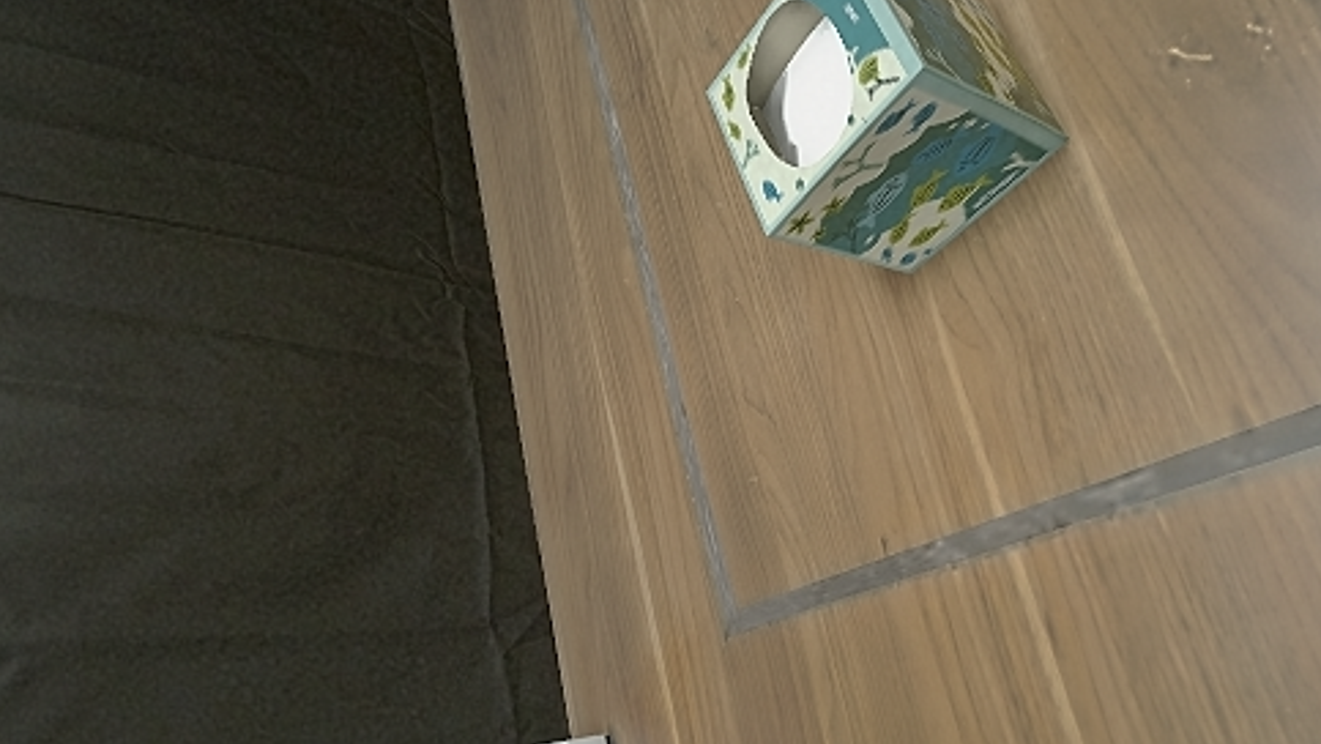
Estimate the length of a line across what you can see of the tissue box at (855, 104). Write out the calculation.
True span ≈ 16.8 cm
Endpoints: (752, 29), (992, 205)
Span in the image = sqrt((992 - 752)^2 + (205 - 29)^2) = 298 px
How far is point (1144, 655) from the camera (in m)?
0.413
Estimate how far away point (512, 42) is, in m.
0.974
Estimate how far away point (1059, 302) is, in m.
0.450
